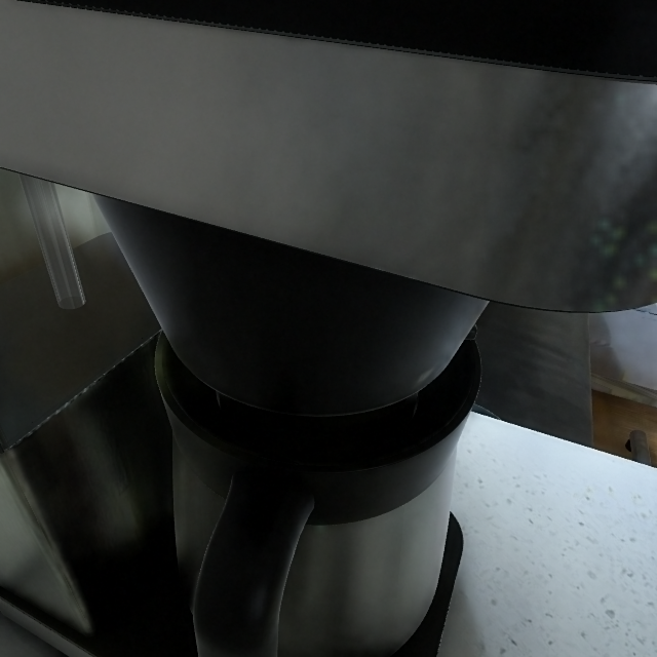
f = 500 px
(1) Point (187,443) and point (471,503): how much farther off is the second one?
Solution: Just about 21.3 cm.
(2) In this picture, how far from the camera is point (619,516)?
Solution: 39.3 cm from the camera.
(3) Is point (317,201) farther from the camera than point (332,346), or is it the other way around?
Solution: It's point (332,346).
